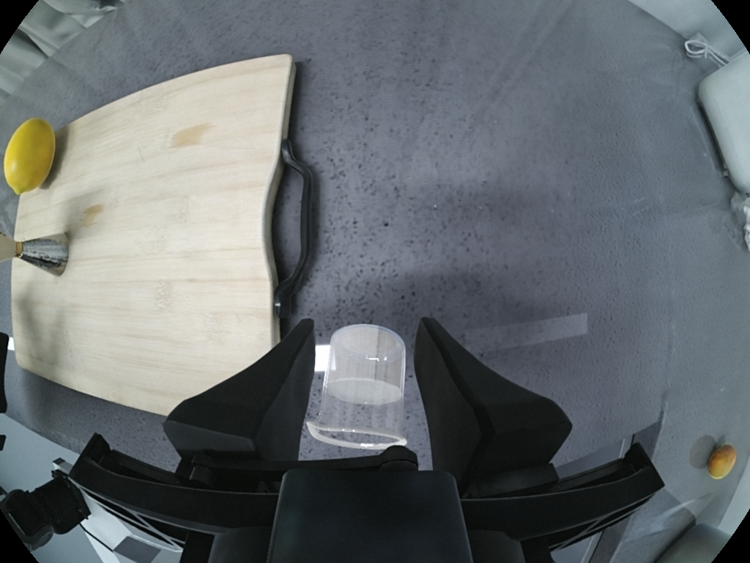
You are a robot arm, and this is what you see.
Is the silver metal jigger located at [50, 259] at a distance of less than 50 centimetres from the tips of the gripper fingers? Yes.
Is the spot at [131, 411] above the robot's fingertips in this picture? No.
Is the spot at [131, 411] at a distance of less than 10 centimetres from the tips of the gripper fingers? No.
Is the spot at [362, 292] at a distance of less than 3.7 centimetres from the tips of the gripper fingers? No.
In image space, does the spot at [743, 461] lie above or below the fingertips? Below.
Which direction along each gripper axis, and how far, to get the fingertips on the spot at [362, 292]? 0.4 centimetres left, 1.6 centimetres down, 7.0 centimetres forward.
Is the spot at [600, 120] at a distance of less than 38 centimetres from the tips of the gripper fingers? Yes.
